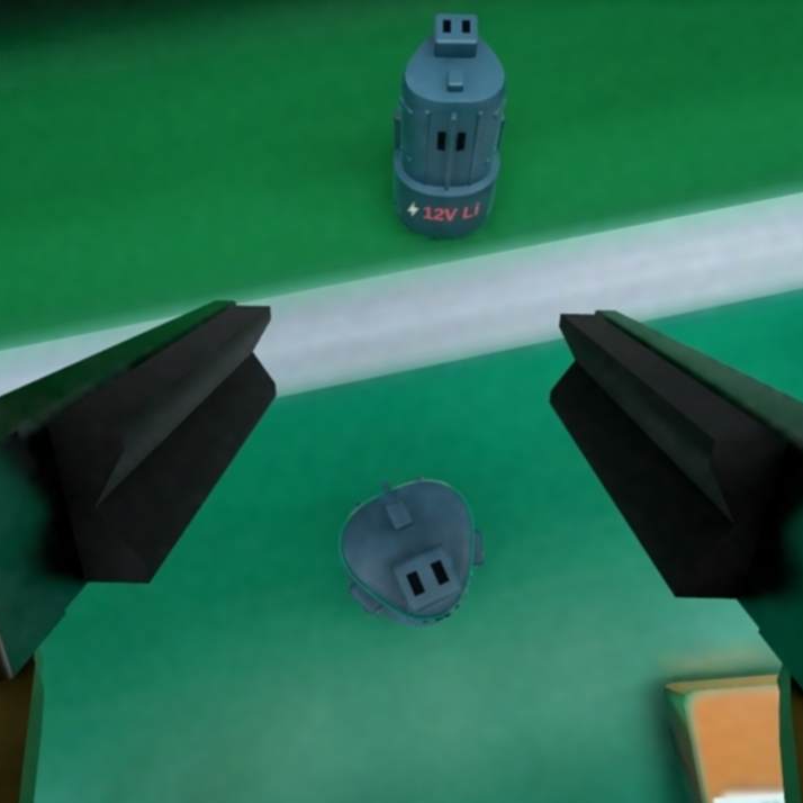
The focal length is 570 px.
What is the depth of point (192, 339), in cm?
9.3
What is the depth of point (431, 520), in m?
0.150
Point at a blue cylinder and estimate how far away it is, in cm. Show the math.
Position in the image: (423, 532)
Edge pixels: (393, 487), (432, 624)
Size in the image = √((432 − 393)² + (624 − 487)²) = 142 px
Real size ≈ 3.7 cm
Distance from the camera = focal length × real size ÷ size in the image = 570 × 3.7 ÷ 142 = 14.9 cm
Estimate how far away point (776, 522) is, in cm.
6.0
